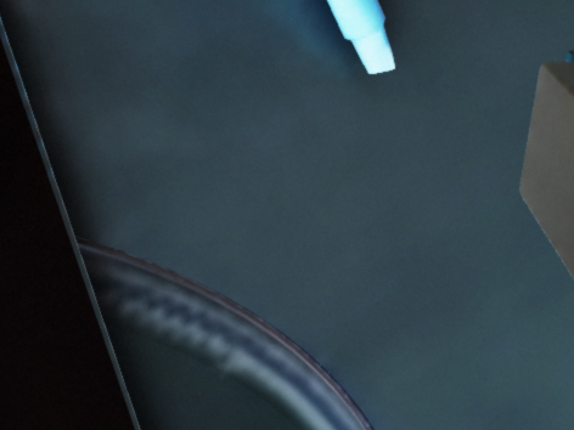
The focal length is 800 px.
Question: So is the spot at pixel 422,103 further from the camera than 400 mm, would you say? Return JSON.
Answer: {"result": false}

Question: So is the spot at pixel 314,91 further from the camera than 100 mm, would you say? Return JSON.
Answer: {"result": true}

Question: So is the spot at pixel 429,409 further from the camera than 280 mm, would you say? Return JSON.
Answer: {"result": false}

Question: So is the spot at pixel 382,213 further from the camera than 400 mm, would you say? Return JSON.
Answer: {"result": false}

